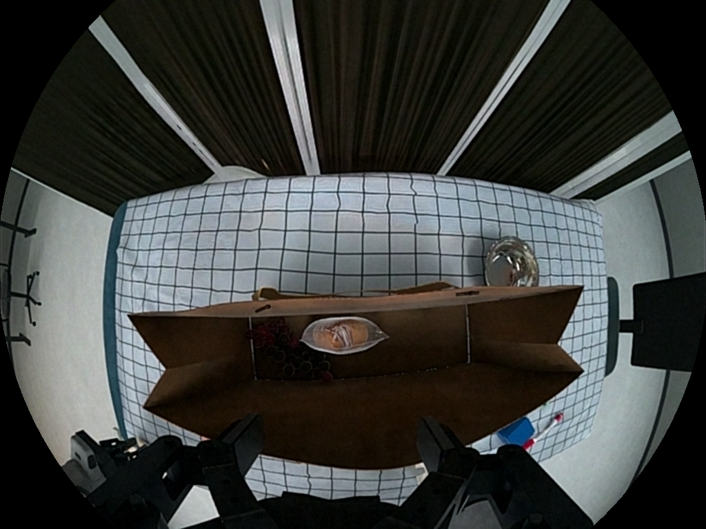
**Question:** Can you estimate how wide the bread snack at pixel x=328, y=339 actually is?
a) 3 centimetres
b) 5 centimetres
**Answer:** b

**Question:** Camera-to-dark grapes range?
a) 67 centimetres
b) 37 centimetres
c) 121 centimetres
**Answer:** b

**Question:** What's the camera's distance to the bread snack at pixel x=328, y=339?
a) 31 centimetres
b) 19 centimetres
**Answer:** a

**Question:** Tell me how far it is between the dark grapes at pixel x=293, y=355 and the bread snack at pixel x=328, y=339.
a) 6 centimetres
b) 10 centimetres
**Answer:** b

